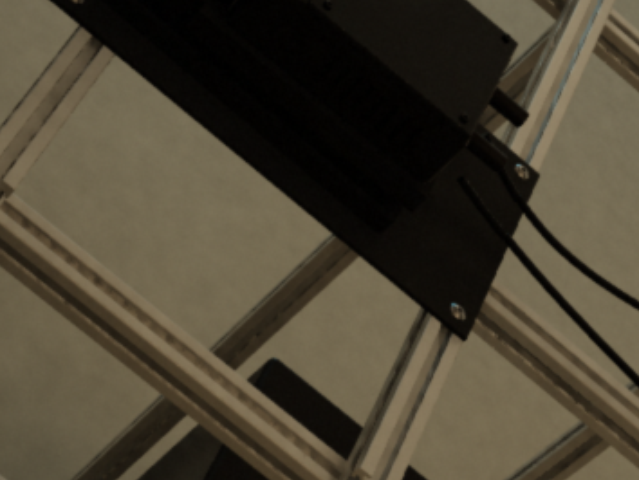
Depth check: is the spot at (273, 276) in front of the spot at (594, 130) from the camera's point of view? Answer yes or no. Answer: yes
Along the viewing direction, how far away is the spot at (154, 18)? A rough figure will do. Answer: around 1.1 m
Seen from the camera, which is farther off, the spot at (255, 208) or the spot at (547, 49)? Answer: the spot at (255, 208)
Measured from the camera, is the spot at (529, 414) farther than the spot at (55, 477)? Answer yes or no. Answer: yes
